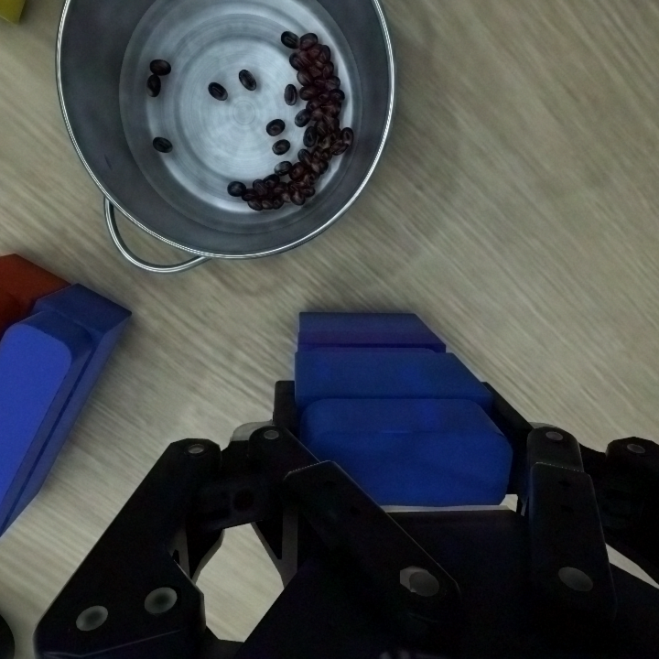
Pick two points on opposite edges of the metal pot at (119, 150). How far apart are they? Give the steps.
Real size ≈ 11.7 cm
Edge pixels: (69, 137), (388, 137)
Size in pixels = 388 - 69 = 319 px
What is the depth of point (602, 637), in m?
0.07
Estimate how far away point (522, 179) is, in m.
0.24
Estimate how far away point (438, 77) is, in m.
0.22
